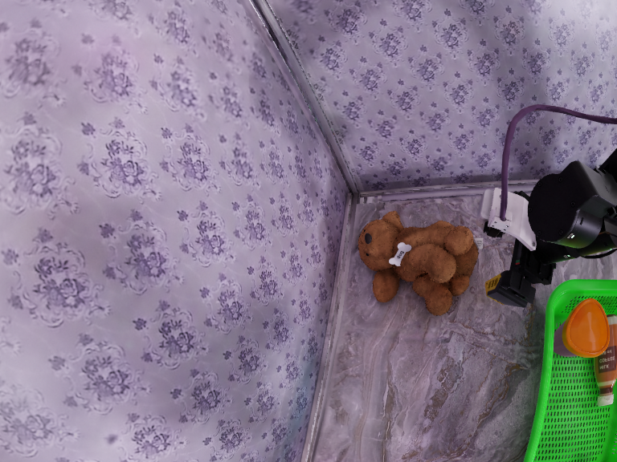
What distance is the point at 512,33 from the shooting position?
30.0 cm

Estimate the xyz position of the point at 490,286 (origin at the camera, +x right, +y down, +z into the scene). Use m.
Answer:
(0.236, 0.073, 0.300)

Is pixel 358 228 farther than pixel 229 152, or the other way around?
pixel 358 228

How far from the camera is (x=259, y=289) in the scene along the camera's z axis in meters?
0.372

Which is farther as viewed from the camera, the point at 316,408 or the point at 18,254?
the point at 316,408

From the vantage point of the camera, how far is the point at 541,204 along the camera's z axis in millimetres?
174

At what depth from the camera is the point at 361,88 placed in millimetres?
498

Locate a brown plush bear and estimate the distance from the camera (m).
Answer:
(441, 271), 0.408 m

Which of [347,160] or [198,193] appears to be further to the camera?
[347,160]

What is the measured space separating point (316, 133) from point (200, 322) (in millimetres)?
460

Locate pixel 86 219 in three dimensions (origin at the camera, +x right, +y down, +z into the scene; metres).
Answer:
(-0.174, -0.009, 0.167)

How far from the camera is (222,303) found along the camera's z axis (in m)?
0.306

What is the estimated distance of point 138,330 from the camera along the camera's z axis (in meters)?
0.202

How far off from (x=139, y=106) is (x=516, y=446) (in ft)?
2.347

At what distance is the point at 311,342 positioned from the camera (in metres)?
0.506

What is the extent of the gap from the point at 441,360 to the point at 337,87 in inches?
22.28

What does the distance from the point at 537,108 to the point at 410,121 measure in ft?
1.189

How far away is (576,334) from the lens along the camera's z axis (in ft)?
0.834
